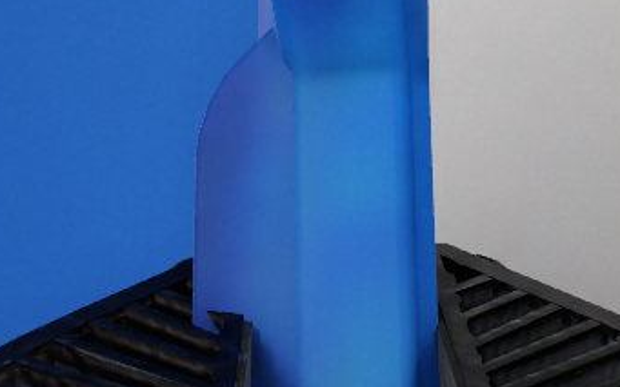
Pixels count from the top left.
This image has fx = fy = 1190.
<question>What distance separates the spot at pixel 322,153 from the spot at pixel 384,249 in cm? Round it.</question>
<answer>1</answer>
<question>Depth estimate for the spot at pixel 384,249, please. (in cm) Round it.</question>
<answer>9</answer>
<question>So how far away from us is the spot at pixel 322,153 in this picture in cm? Round it.</question>
<answer>9</answer>
<question>What's the range from the camera to the spot at pixel 175,384 in cm? Round it.</question>
<answer>8</answer>
<question>From where this photo was taken, how far away is the spot at pixel 317,168 in cm? Round it.</question>
<answer>9</answer>
<question>The spot at pixel 528,242 — depth in cm? Round it.</question>
<answer>26</answer>
<question>How far is the spot at pixel 499,360 away from the spot at pixel 175,384 in cm? Round it.</question>
<answer>2</answer>
<question>What's the range from the camera to the spot at pixel 499,360 in cm? Round it.</question>
<answer>9</answer>
